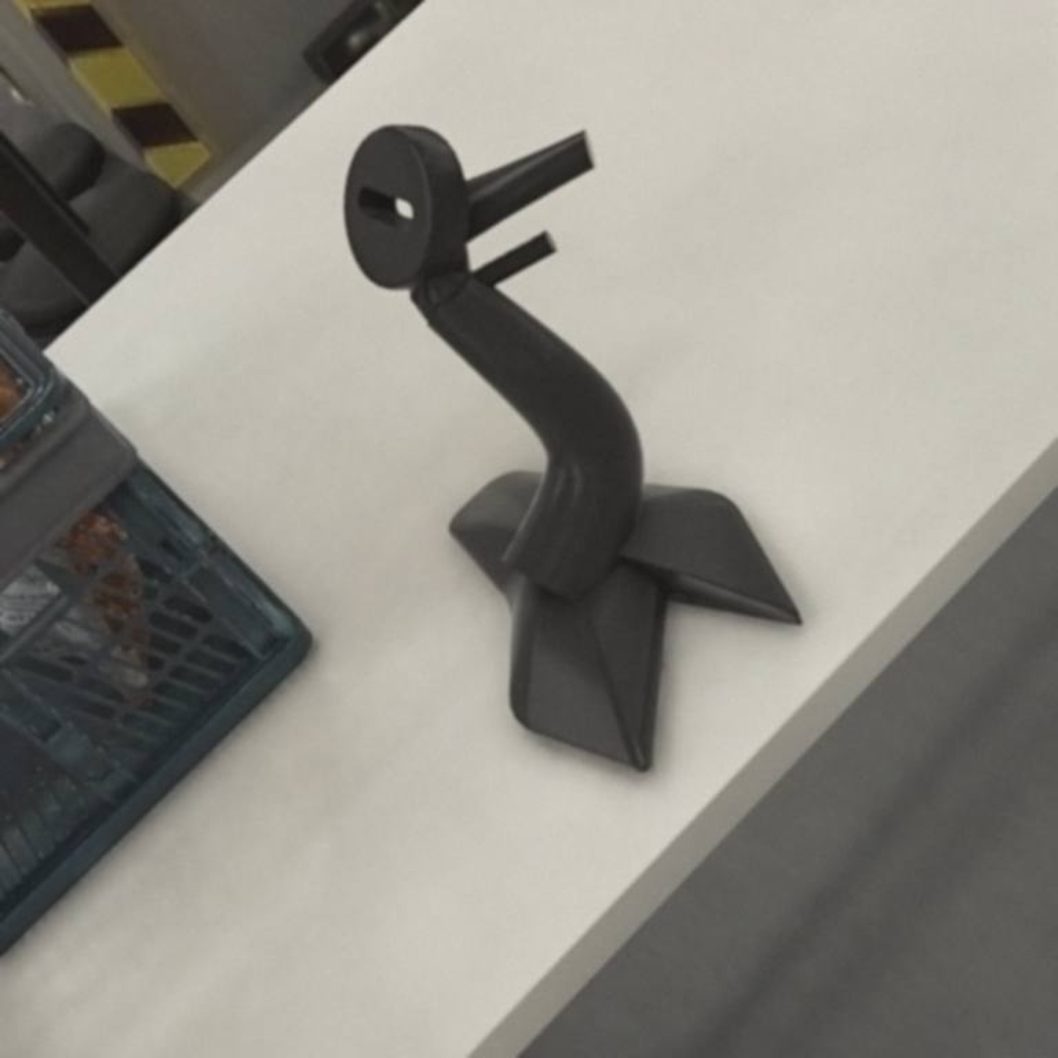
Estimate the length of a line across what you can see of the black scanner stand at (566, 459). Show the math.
Real size ~ 21.0 cm
Opposite edges: (418, 125), (661, 674)
Size in the image = sqrt((661 - 418)**2 + (674 - 125)**2) = 600 px
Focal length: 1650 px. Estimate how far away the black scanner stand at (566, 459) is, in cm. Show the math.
Depth = focal length * real size / size in the image = 1650 * 21.0 / 600 = 57.8 cm
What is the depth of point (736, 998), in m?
1.313
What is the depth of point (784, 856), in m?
1.374
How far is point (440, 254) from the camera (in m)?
0.566
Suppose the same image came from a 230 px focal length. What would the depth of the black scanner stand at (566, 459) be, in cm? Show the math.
Depth = focal length * real size / size in the image = 230 * 21.0 / 600 = 8.1 cm
